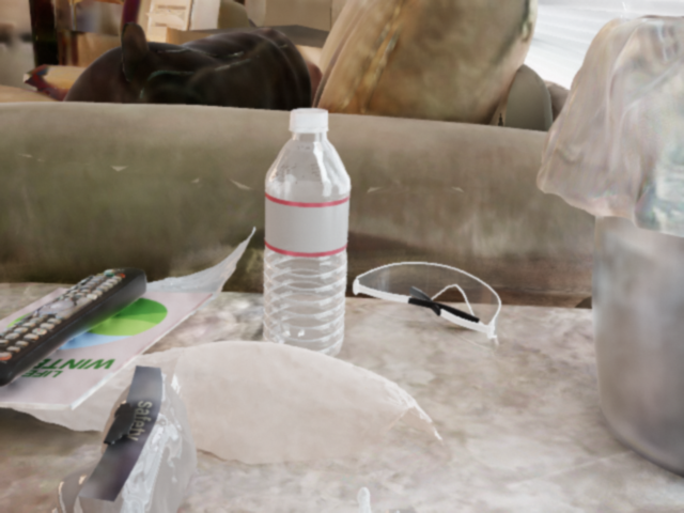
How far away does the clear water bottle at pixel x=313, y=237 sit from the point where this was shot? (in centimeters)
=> 54.9 centimeters
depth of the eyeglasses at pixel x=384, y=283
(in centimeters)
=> 71.4 centimeters
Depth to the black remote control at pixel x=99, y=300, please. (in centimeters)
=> 58.9 centimeters
